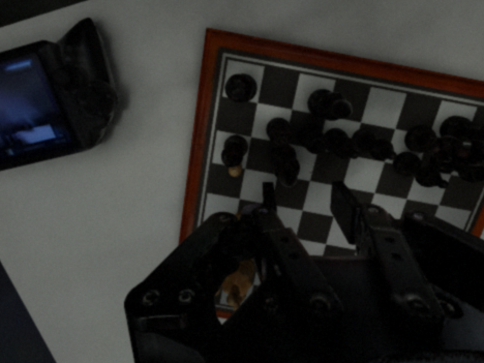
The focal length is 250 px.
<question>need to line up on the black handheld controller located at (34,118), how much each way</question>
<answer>26.9 centimeters to the left; 3.5 centimeters up</answer>
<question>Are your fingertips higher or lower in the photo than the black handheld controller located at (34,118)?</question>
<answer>Lower</answer>
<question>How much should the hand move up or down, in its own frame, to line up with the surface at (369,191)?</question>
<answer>5.2 centimeters down</answer>
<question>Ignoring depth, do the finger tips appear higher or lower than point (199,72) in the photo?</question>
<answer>Lower</answer>
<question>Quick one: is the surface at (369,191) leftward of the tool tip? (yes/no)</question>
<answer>No</answer>
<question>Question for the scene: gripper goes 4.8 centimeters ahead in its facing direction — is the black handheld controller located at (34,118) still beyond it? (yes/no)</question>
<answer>Yes</answer>
